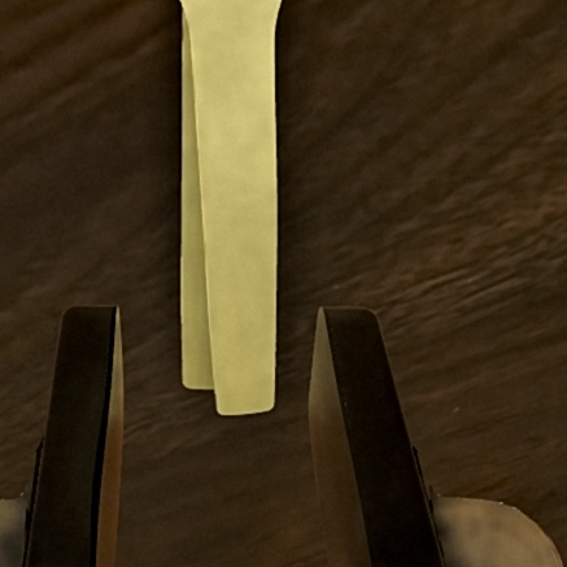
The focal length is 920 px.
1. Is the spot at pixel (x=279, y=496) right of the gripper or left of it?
Right
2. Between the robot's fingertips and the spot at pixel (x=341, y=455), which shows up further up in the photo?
The robot's fingertips
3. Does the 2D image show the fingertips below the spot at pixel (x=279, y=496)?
No
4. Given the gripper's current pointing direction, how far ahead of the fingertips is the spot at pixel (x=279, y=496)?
1.8 inches
